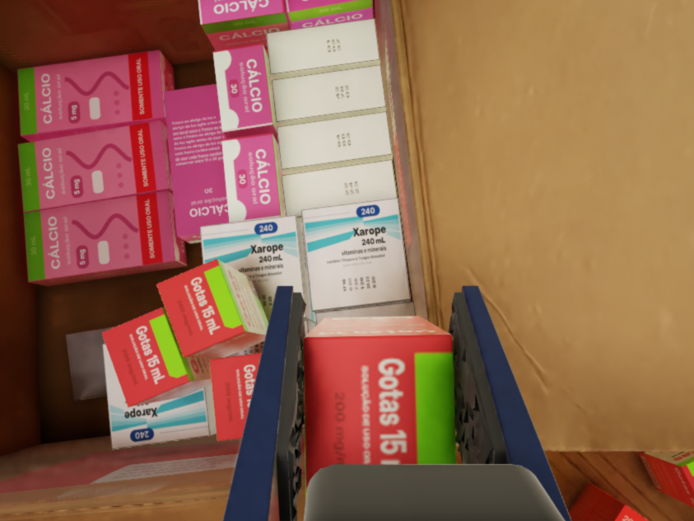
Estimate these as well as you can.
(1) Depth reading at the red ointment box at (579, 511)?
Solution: 54.1cm.
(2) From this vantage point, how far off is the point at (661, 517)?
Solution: I'd estimate 55.6cm.
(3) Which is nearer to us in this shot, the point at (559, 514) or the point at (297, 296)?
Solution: The point at (559, 514) is nearer.
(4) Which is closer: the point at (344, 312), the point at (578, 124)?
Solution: The point at (578, 124) is in front.
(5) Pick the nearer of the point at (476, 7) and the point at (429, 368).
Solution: It looks like the point at (429, 368) is nearer.
